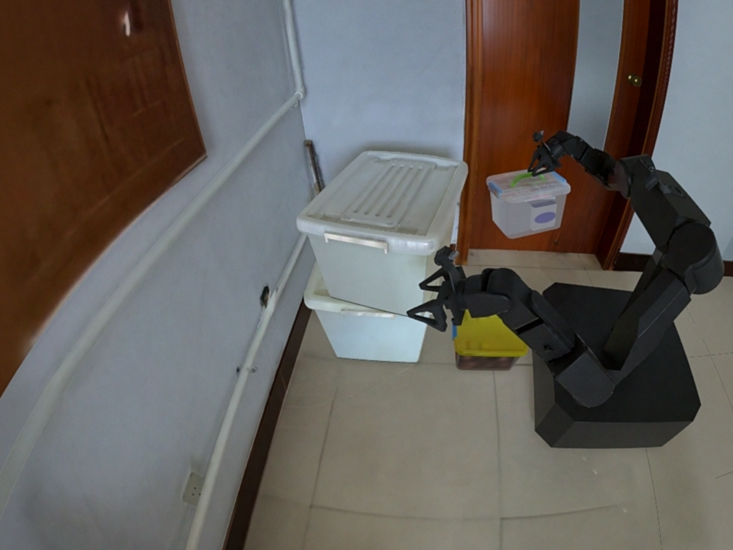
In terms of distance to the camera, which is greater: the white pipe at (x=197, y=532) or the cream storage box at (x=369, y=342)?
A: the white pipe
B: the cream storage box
B
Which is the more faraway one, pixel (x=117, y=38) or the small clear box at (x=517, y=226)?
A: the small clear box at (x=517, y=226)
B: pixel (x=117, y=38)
A
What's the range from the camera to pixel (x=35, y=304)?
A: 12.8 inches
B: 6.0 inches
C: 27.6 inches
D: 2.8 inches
A
